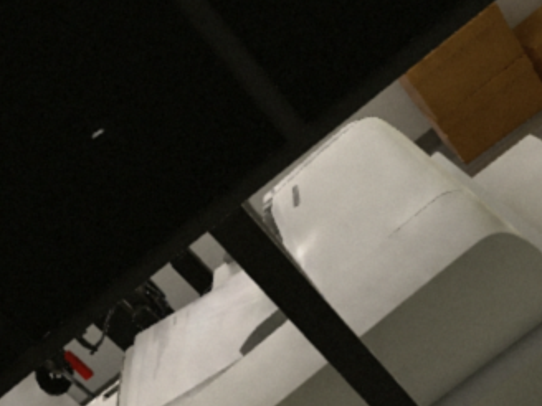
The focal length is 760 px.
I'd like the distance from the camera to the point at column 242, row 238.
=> 20.9 inches or so.
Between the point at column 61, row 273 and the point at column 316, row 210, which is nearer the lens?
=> Should be the point at column 61, row 273.
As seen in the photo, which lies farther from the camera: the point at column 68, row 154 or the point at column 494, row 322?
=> That's the point at column 494, row 322.
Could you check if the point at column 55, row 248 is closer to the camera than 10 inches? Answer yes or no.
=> no
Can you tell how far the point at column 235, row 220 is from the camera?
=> That's 20.7 inches.
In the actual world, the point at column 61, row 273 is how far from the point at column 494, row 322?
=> ~17.8 inches
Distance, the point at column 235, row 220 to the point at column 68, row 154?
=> That's roughly 4.7 inches.
